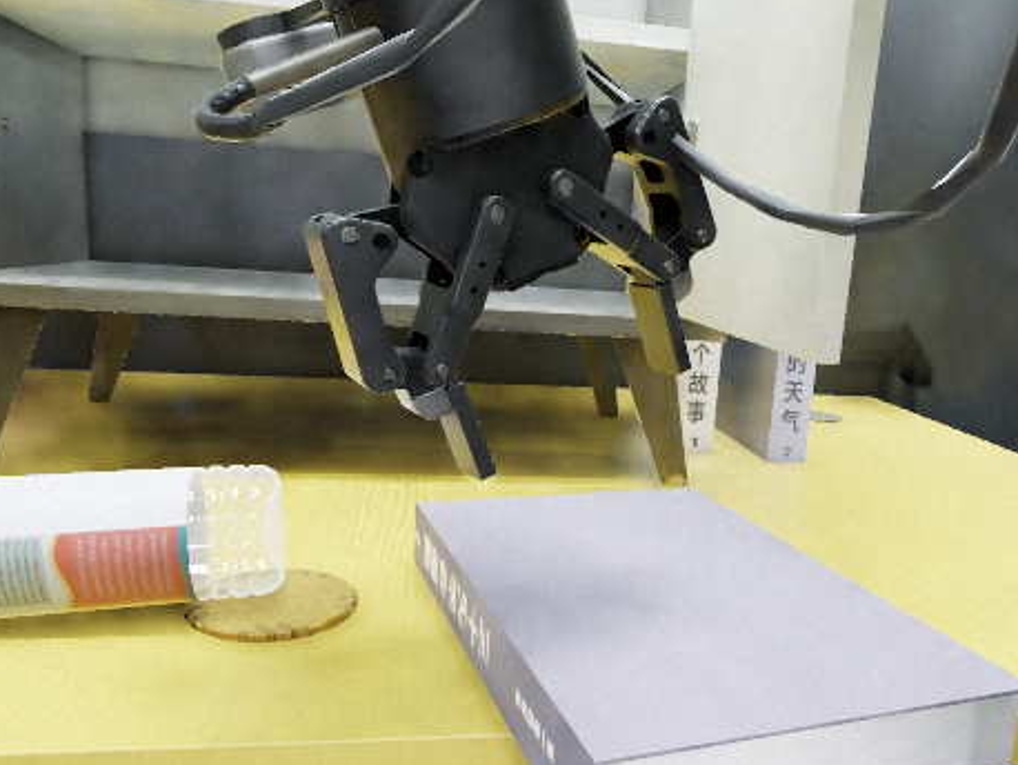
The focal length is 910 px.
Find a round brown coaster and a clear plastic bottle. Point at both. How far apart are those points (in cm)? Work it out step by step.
Round brown coaster: pixel (272, 621), depth: about 40.9 cm
Clear plastic bottle: pixel (170, 519), depth: about 39.7 cm
Offset in the image plane: about 6.2 cm
Depth offset = 40.9 - 39.7 = 1.2 cm
Total distance = sqrt(offset in the image plane^2 + depth offset^2) = sqrt(6.2^2 + 1.2^2) = 6.3 cm
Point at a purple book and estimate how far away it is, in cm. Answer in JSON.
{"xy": [767, 697], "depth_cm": 30.7}
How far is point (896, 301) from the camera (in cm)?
106.9
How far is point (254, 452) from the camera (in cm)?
71.6
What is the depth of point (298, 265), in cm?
88.0
